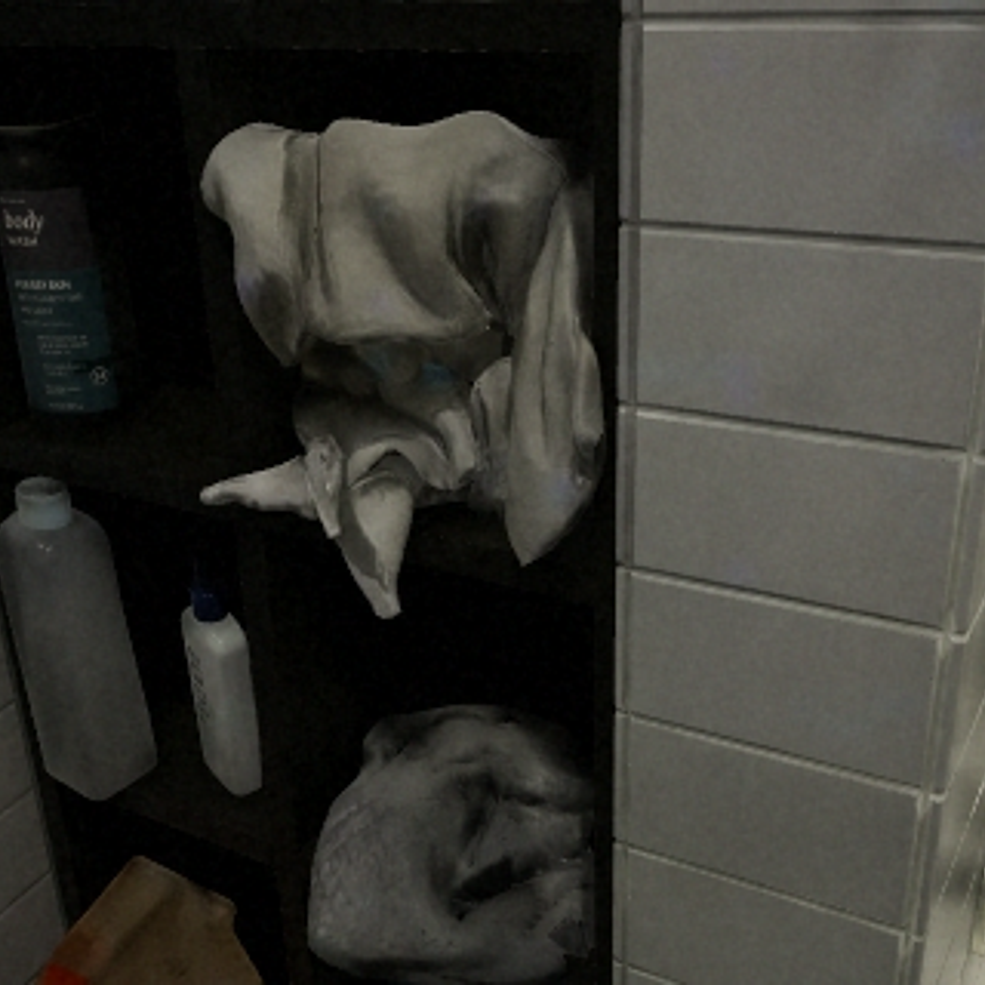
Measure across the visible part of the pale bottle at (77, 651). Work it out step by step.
True span: about 7.0 cm
Opposite edges: (22, 664), (128, 640)
Span in pixels = sqrt((128 - 22)^2 + (664 - 640)^2) = 109 px
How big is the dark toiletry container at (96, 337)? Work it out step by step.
True span: about 18.0 cm
Opposite edges: (41, 120), (89, 427)
Span in pixels = sqrt((89 - 41)^2 + (427 - 120)^2) = 311 px
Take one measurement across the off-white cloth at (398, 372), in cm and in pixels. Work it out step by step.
True span: about 19.3 cm
Opposite edges: (388, 123), (406, 534)
Span in pixels = sqrt((406 - 388)^2 + (534 - 123)^2) = 411 px
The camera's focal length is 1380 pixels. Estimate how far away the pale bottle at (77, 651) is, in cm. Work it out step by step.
Depth = focal length * true span / span in pixels = 1380 * 7.0 / 109 = 88.6 cm
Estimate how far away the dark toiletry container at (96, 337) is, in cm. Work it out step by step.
Depth = focal length * true span / span in pixels = 1380 * 18.0 / 311 = 79.9 cm
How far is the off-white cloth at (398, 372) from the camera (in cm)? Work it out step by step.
Depth = focal length * true span / span in pixels = 1380 * 19.3 / 411 = 64.8 cm
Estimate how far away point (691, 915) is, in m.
0.642
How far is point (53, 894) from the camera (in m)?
1.014
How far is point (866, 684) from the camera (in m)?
0.546
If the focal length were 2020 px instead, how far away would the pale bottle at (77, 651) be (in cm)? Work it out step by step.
Depth = focal length * true span / span in pixels = 2020 * 7.0 / 109 = 129.7 cm
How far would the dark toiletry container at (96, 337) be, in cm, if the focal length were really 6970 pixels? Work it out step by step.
Depth = focal length * true span / span in pixels = 6970 * 18.0 / 311 = 403.4 cm
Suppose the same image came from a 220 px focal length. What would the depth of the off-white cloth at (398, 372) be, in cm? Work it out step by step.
Depth = focal length * true span / span in pixels = 220 * 19.3 / 411 = 10.3 cm
